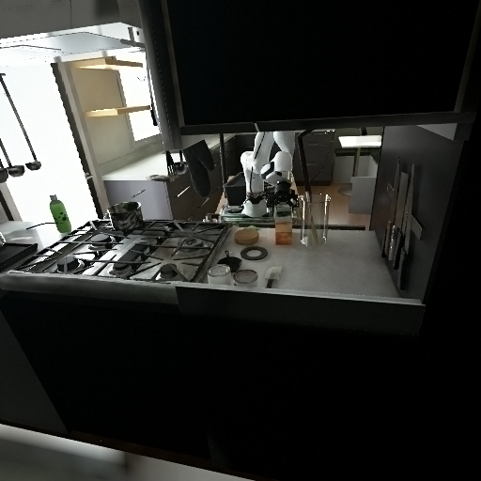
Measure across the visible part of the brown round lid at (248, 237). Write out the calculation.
Real span ≈ 11.1 cm
Endpoints: (234, 237), (259, 237)
Span in the image = 259 − 234 = 25 px
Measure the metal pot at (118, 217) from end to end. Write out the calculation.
Real span ≈ 14.9 cm
Endpoints: (109, 219), (141, 213)
Span in the image = √((141 − 109)² + (219 − 213)²) = 33 px
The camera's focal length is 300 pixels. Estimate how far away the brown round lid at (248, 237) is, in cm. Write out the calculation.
Depth = focal length × real span / span in the image = 300 × 11.1 / 25 = 133.2 cm
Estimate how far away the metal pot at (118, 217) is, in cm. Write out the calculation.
Depth = focal length × real span / span in the image = 300 × 14.9 / 33 = 135.5 cm
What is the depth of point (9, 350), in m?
1.29
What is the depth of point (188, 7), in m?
0.60
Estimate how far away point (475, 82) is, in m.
0.53
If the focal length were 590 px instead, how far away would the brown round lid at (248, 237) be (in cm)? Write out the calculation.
Depth = focal length × real span / span in the image = 590 × 11.1 / 25 = 262.0 cm
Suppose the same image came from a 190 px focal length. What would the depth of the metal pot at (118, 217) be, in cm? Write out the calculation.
Depth = focal length × real span / span in the image = 190 × 14.9 / 33 = 85.8 cm
